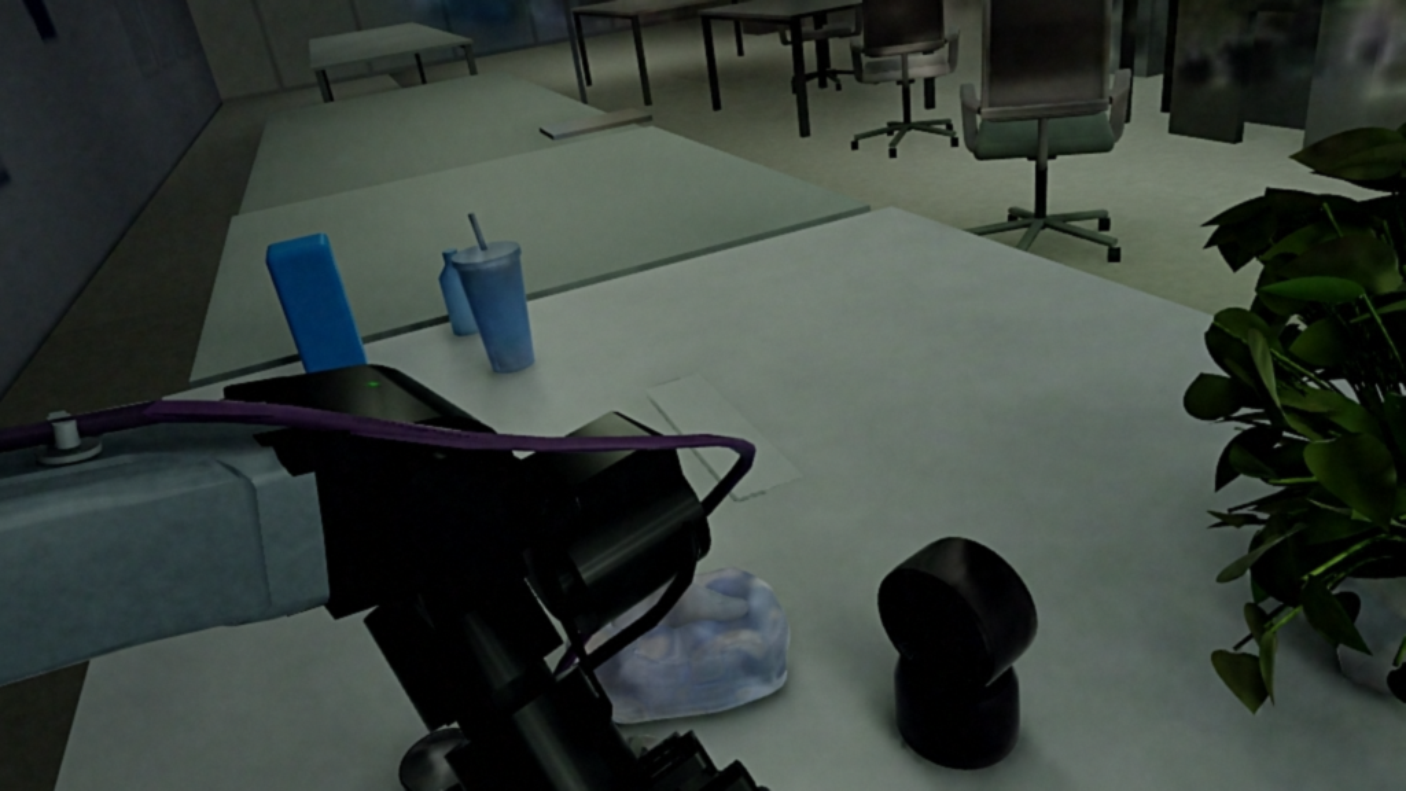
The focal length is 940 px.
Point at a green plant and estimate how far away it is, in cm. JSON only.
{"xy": [1354, 528], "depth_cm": 48.8}
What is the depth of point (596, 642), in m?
0.669
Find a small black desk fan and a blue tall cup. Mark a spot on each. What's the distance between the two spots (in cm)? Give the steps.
Small black desk fan: at (961, 591), depth ≈ 55.7 cm
Blue tall cup: at (493, 275), depth ≈ 120.6 cm
Difference in the image plane ≈ 50.3 cm
Depth difference = 120.6 - 55.7 = 64.9 cm
Distance = sqrt(difference in the image plane^2 + depth difference^2) = sqrt(50.3^2 + 64.9^2) = 82.1 cm
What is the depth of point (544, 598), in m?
0.376
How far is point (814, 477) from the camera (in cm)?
93.5
